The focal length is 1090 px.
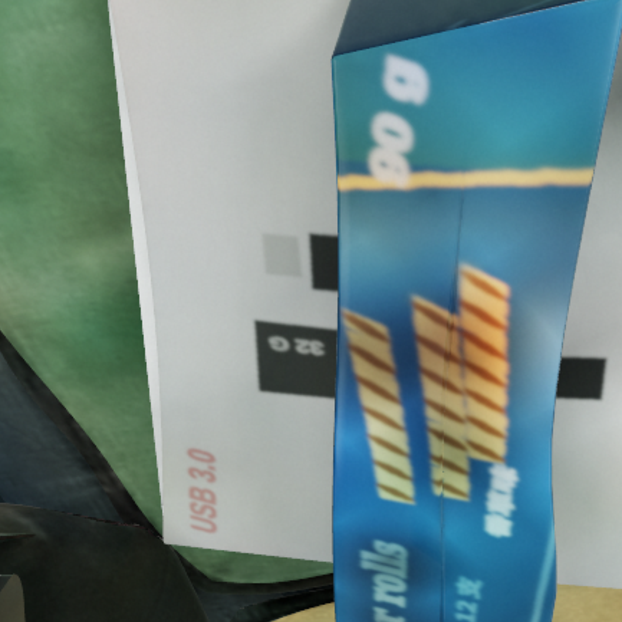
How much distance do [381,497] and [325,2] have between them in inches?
4.51

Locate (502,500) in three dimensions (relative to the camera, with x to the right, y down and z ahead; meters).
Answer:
(0.045, 0.045, 0.257)

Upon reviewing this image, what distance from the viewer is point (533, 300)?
22.4 centimetres

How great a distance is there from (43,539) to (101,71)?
17.6cm

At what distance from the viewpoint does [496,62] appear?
19.4 centimetres

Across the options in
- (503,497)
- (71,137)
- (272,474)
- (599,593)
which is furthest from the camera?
(599,593)

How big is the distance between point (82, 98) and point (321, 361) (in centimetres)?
9.7

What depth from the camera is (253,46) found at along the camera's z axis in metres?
0.247

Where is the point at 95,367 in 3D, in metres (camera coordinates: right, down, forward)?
(-0.071, 0.019, 0.362)

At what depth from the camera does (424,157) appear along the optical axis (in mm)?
208

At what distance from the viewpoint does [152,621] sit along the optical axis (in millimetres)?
384

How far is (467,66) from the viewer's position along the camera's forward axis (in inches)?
7.67

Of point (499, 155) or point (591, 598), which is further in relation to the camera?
point (591, 598)

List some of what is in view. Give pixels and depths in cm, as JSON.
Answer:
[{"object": "blue cookie box", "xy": [421, 487], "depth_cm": 25.7}]

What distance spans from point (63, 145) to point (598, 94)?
166 mm

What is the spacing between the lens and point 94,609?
37.4 cm

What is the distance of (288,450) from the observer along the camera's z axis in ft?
1.059

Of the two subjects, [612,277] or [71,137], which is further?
[71,137]
